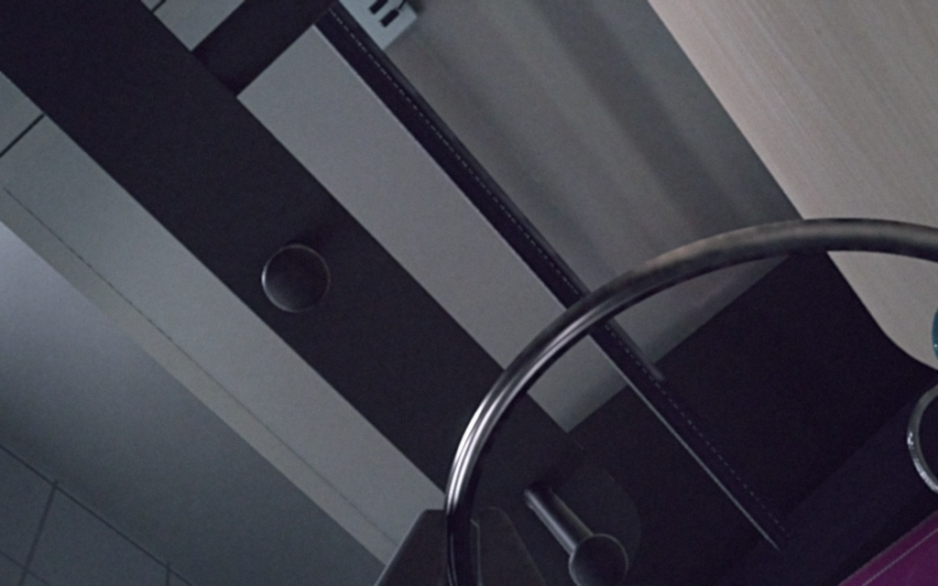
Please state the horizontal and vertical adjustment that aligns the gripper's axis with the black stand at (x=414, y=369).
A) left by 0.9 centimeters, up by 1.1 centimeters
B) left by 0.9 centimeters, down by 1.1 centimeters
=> B)
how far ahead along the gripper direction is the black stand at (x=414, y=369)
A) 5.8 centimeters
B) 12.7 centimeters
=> A)
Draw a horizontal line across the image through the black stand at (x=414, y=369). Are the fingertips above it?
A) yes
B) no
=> B)
